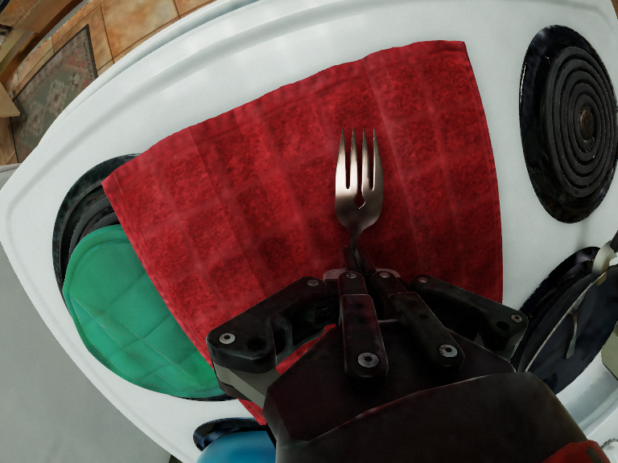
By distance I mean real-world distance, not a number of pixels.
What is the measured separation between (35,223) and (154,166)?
0.17m

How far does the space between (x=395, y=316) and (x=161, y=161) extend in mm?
146

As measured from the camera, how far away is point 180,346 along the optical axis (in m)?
0.19

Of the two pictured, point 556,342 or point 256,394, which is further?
point 556,342

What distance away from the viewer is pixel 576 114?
0.14 meters

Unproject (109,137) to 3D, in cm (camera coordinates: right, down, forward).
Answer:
(-14.0, -6.6, 15.2)

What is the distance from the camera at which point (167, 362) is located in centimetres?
19.2

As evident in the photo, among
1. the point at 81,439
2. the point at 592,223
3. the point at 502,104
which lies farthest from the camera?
the point at 81,439

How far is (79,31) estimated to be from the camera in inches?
29.75

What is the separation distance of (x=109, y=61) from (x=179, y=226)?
4.285 ft

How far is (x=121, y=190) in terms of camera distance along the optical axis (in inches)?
5.52

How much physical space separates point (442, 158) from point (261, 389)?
165mm

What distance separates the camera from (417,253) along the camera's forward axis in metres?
0.18

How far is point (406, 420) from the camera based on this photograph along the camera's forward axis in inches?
1.36

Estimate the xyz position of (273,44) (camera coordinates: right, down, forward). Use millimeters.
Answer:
(-22, -112, 140)

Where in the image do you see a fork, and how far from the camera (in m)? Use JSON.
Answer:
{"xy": [371, 211], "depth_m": 0.146}

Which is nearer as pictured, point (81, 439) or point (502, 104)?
point (502, 104)

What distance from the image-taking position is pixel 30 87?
0.81 meters

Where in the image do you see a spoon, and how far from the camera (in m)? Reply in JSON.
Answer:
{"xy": [572, 342], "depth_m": 0.219}
